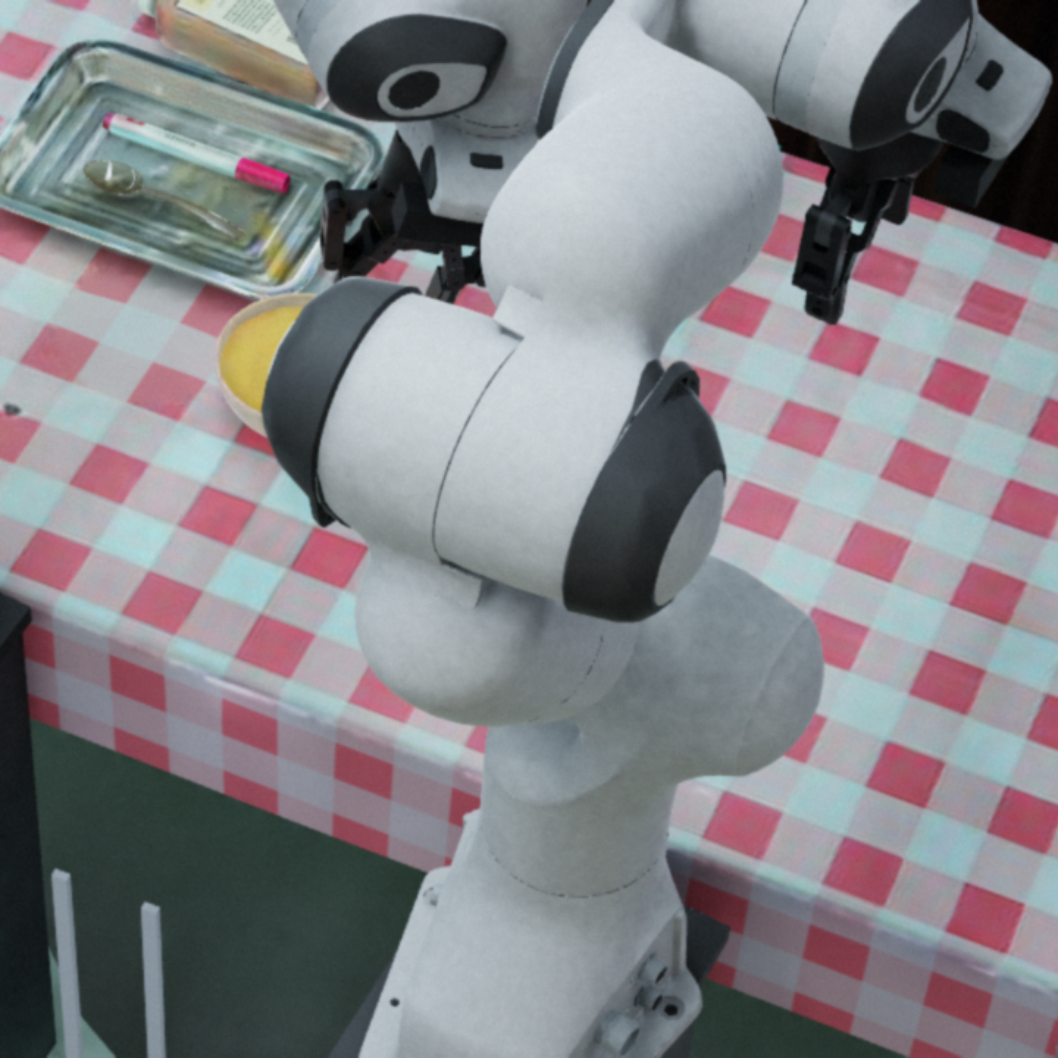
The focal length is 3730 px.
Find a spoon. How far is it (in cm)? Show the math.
Pixel: (113, 175)
Edges: (84, 166), (226, 219)
Span in the image = √((226 - 84)² + (219 - 166)²) = 152 px
Real span ≈ 11.3 cm
Depth = focal length · real span / span in the image = 3730 · 11.3 / 152 = 277.3 cm
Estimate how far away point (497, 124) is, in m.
2.298
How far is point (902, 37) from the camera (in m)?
1.928
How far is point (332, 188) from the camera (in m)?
2.389
